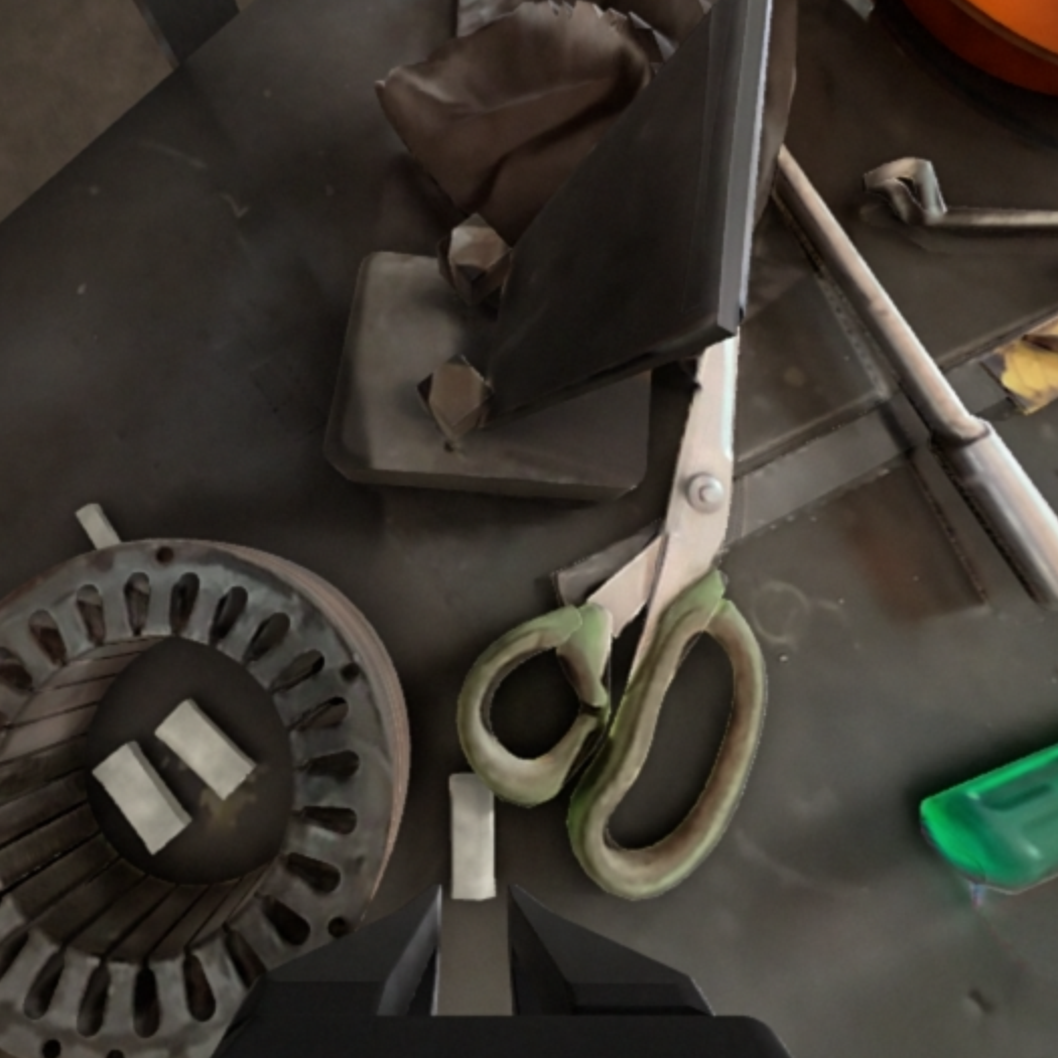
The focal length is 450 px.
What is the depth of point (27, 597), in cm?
12.2
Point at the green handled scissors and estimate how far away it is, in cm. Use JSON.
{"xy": [696, 508], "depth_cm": 14.7}
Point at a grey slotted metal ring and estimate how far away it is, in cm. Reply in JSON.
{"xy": [146, 1010], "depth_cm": 11.2}
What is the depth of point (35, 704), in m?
0.12
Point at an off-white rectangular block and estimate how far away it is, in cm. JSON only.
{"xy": [474, 803], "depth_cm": 13.6}
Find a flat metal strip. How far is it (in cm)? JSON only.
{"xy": [881, 432], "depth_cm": 15.6}
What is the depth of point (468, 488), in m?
0.15
